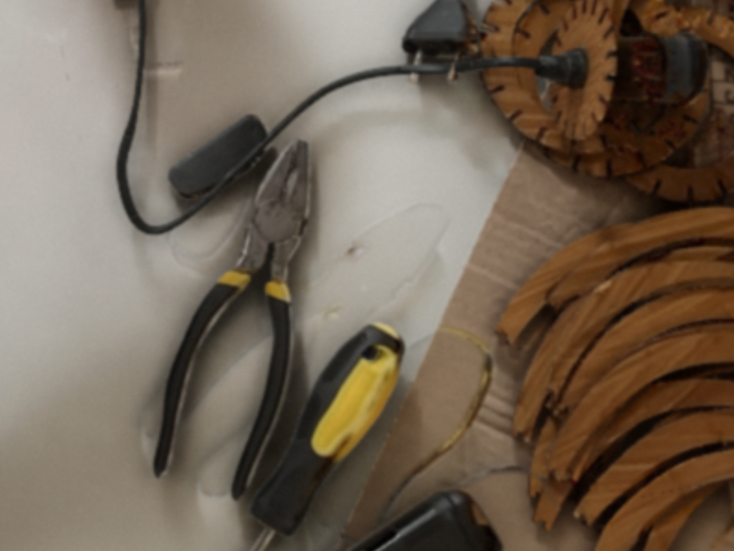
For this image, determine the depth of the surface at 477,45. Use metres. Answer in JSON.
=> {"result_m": 0.489}
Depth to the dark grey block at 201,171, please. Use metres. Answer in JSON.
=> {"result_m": 0.478}
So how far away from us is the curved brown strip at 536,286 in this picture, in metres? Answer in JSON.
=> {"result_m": 0.492}
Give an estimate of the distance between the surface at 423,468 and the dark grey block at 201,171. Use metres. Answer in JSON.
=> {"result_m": 0.161}
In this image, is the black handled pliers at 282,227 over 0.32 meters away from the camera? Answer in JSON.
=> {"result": true}
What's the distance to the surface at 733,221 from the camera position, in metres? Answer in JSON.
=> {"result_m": 0.494}
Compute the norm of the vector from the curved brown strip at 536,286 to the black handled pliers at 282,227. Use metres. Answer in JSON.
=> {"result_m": 0.115}
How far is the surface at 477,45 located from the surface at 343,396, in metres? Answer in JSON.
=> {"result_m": 0.165}
